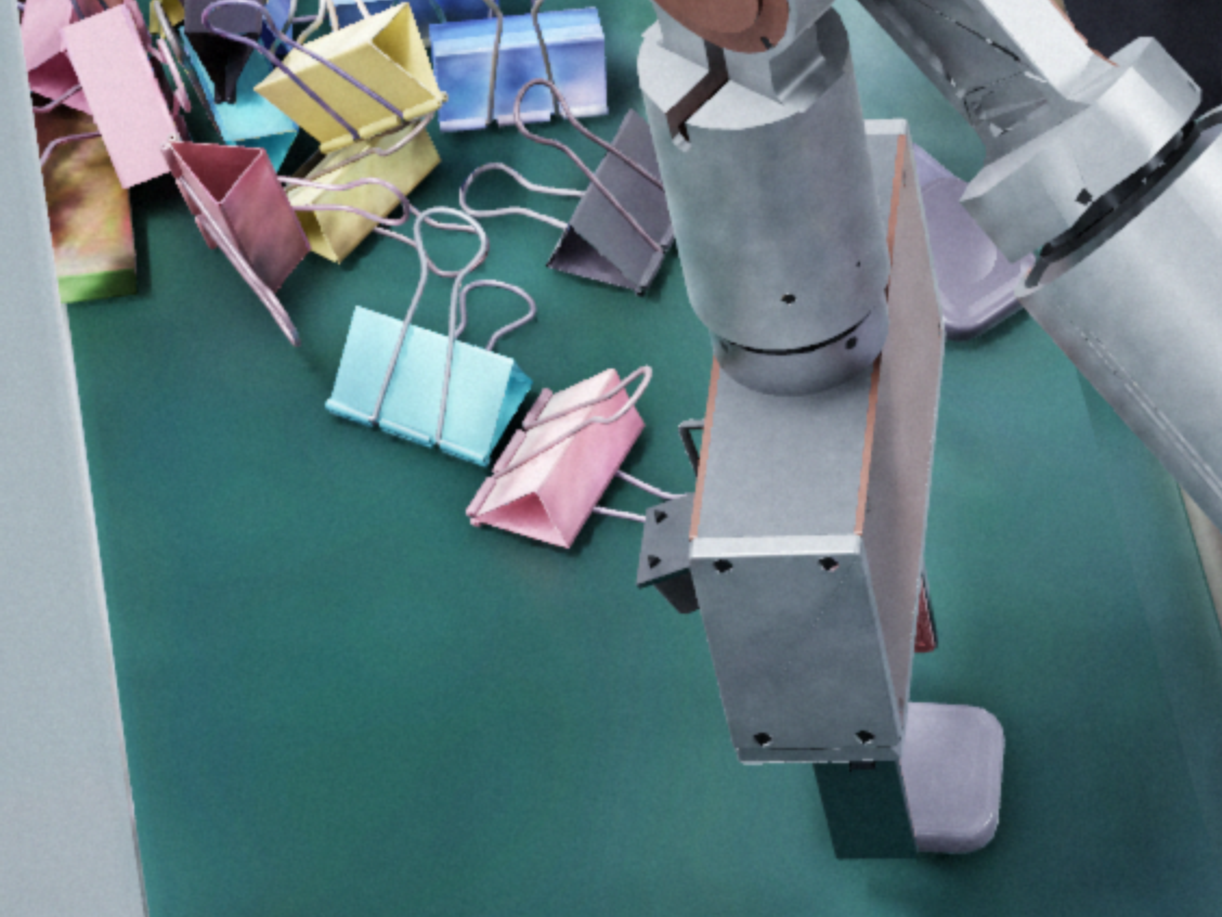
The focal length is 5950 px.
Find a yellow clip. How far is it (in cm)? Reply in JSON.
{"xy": [349, 81], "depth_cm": 176.4}
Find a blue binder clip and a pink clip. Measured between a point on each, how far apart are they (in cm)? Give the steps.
Blue binder clip: pixel (497, 46), depth ≈ 180.6 cm
Pink clip: pixel (102, 68), depth ≈ 179.3 cm
Offset in the image plane ≈ 11.8 cm
Depth offset = 180.6 - 179.3 = 1.3 cm
Distance = √(offset in the image plane² + depth offset²) = √(11.8² + 1.3²) = 11.9 cm
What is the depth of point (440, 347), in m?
1.741
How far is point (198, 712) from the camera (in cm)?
168.3
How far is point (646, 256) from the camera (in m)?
1.790
